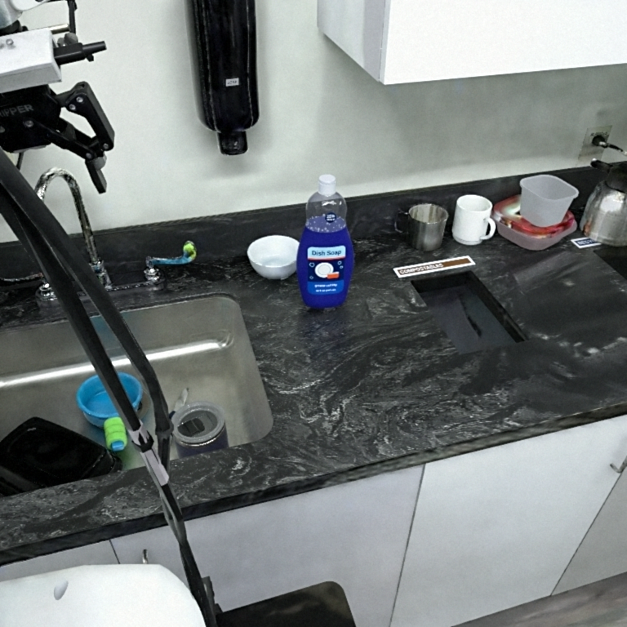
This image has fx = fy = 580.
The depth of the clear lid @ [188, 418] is 995 mm.
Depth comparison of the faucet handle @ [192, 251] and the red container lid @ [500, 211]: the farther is the red container lid.
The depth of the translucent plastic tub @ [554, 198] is 1347 mm.
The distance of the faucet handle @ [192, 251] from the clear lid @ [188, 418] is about 342 mm.
